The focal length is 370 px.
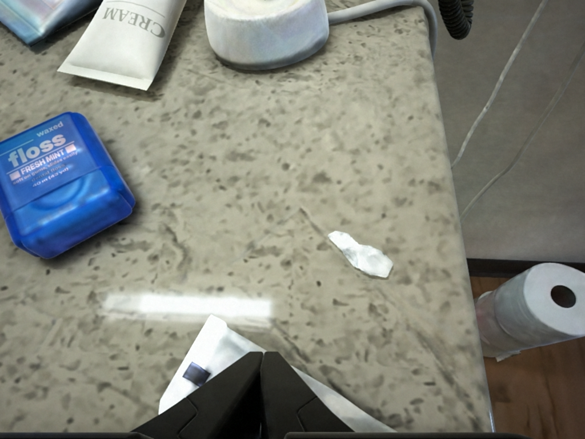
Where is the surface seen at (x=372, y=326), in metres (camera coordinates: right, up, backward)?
(0.028, -0.037, -0.129)

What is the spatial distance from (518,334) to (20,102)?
0.815 metres

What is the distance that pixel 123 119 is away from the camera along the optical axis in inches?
6.74

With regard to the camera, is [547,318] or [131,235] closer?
[131,235]

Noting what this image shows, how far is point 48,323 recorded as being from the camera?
0.426ft

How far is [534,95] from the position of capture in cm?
46.1

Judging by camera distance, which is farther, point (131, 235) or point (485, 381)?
point (131, 235)

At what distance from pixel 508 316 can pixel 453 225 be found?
676 mm

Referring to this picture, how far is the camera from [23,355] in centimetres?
12.5

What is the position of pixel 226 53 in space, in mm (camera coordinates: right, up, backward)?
(-31, 79, -178)

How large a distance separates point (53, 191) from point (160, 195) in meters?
0.037

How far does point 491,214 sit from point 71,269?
2.500ft

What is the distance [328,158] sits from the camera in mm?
161

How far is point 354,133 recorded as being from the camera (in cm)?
16.7

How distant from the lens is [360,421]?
107 mm

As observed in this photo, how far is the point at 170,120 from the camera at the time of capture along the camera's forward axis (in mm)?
170

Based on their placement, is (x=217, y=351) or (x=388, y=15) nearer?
(x=217, y=351)
